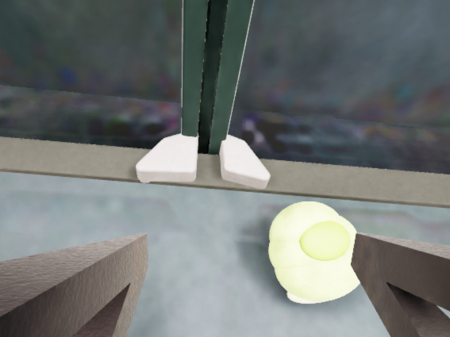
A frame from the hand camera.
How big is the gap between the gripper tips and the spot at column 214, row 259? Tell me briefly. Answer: Distance is 10.7 centimetres.
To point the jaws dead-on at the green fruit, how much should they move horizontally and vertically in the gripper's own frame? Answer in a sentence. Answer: Move 4.1 centimetres right and 5.0 centimetres down to align with the green fruit.
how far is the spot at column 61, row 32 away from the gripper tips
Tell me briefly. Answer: That's about 19.9 centimetres.
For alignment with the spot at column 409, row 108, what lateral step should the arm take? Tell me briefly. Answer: Something like 13.1 centimetres right.
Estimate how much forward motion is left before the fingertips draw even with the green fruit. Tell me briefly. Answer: 5.7 centimetres from the fingertips.
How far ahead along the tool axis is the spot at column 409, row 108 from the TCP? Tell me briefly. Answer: I'd say 18.8 centimetres.
